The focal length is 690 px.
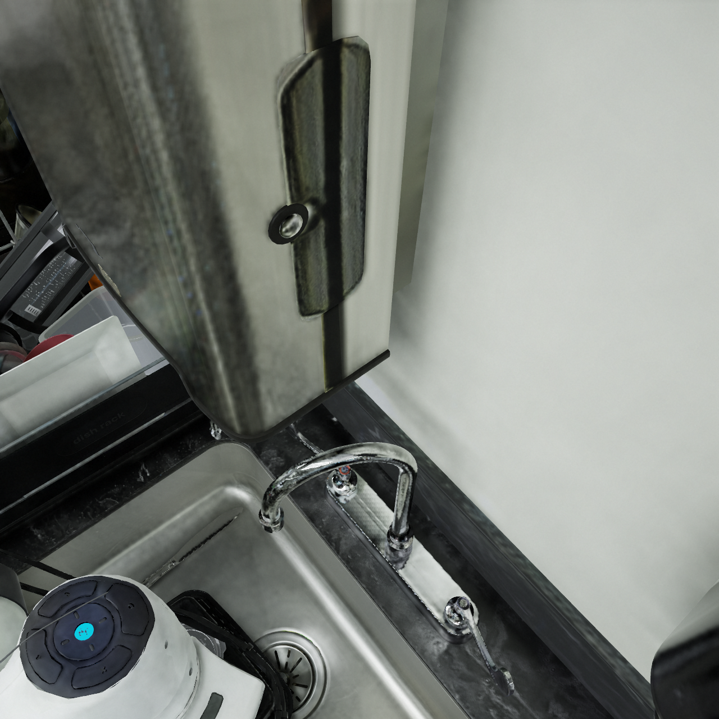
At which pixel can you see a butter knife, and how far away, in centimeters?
[200, 542], 98.2 centimeters

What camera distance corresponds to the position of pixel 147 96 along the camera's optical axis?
0.986 ft

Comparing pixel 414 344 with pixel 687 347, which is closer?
pixel 687 347

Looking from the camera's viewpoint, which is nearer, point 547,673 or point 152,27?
point 152,27

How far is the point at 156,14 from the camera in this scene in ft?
0.884

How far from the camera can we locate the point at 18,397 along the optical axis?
0.718 metres

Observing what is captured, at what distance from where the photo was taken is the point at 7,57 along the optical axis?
428 millimetres

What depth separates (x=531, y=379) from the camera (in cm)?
54.5

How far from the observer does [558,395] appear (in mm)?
528

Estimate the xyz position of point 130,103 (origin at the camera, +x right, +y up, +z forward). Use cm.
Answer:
(-10.3, 11.5, 31.1)

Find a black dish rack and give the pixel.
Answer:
[117, 421]

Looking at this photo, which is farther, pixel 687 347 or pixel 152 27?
pixel 687 347

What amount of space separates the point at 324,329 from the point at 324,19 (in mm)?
229

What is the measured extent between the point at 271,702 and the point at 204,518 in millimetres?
279

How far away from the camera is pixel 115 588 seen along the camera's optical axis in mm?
416

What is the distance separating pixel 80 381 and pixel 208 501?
32.9cm

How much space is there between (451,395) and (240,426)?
223 millimetres

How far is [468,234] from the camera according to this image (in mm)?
509

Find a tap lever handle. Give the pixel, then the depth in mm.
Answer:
[499, 678], 676 mm

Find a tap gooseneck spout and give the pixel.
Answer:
(271, 523)

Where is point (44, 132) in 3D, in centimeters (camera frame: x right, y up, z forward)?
(-21.1, 15.2, 46.2)
